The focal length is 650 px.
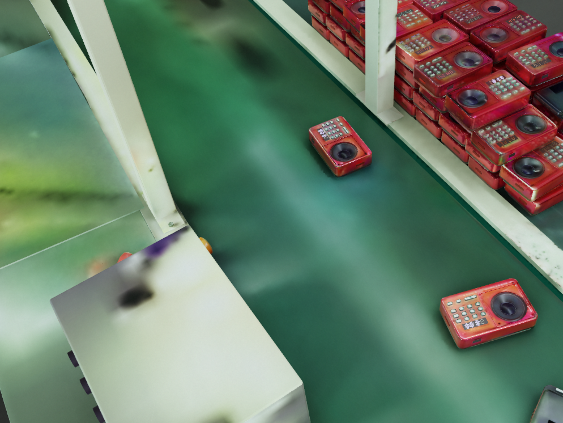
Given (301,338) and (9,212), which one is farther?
(9,212)

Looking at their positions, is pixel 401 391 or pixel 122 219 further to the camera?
pixel 122 219

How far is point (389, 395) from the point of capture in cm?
84.6

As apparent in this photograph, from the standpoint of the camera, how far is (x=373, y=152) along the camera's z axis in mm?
1134

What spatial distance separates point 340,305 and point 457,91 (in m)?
0.384

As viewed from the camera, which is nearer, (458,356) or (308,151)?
(458,356)

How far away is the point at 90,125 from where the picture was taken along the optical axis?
125.1cm

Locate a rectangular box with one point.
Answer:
[153,327]

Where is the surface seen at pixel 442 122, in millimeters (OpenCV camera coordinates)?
(270, -149, 1085)

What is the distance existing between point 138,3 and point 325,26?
0.486m

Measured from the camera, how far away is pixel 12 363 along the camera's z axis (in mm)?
931

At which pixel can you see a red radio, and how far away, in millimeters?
[503,318], 868 millimeters

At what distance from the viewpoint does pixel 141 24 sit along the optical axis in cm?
147.4

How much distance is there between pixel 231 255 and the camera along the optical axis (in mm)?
1022

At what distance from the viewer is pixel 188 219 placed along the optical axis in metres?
1.080

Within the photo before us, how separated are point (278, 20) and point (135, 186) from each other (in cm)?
53.0

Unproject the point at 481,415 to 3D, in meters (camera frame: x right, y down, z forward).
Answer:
(0.252, 0.258, 0.816)

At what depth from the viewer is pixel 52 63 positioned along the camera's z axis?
1.396 meters

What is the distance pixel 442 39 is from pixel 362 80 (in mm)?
190
